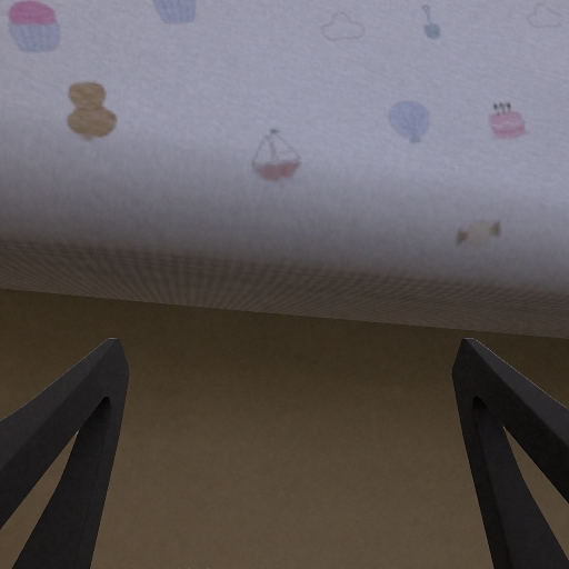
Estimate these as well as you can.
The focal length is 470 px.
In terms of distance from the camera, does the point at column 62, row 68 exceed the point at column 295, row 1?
no
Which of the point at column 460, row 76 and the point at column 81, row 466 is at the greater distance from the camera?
point at column 460, row 76
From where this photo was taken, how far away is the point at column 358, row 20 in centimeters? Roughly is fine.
25
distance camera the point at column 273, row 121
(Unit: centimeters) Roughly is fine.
23
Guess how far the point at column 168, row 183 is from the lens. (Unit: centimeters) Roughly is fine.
22
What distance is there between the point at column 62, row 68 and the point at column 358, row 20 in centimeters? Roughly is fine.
15
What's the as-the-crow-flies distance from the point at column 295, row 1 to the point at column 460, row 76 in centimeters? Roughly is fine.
10
